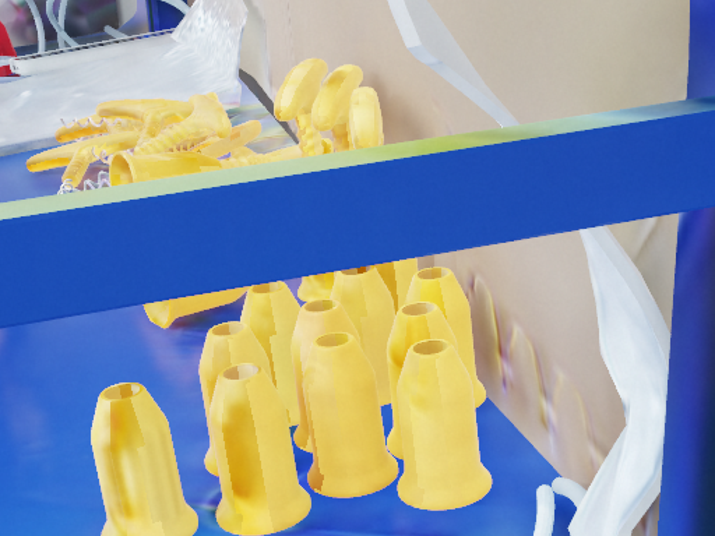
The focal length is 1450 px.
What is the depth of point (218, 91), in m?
1.08
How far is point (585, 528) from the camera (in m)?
0.44
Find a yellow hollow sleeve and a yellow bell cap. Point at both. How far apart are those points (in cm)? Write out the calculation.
Yellow hollow sleeve: pixel (351, 433), depth ≈ 51.1 cm
Yellow bell cap: pixel (145, 437), depth ≈ 48.4 cm
Difference in the image plane ≈ 6.7 cm
Depth difference = 51.1 − 48.4 = 2.7 cm
Total distance = √(difference in the image plane² + depth difference²) = √(6.7² + 2.7²) = 7.2 cm
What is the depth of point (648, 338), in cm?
36.8
